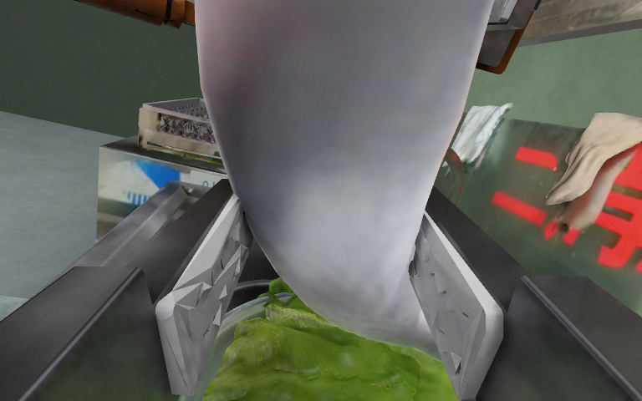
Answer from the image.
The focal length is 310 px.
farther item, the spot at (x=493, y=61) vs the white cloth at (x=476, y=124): The white cloth at (x=476, y=124).
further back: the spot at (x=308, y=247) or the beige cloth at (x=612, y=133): The beige cloth at (x=612, y=133).
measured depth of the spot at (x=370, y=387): 229 millimeters.
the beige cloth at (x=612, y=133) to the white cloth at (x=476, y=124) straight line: 282 millimeters.
